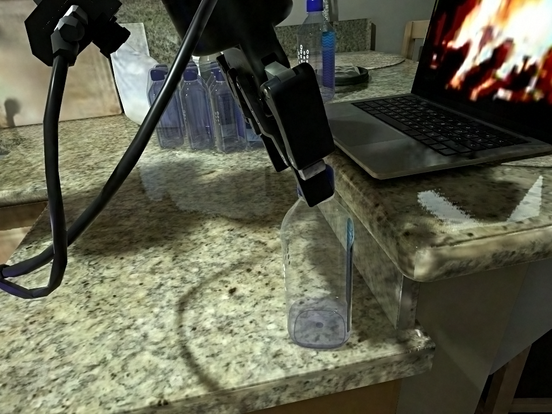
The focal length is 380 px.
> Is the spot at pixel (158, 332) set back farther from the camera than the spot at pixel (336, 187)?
Nope
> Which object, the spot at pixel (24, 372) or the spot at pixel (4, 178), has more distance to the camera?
The spot at pixel (4, 178)
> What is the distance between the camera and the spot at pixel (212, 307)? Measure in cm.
43.7 cm
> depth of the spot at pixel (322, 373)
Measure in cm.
35.7 cm
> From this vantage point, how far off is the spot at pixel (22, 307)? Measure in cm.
46.0 cm
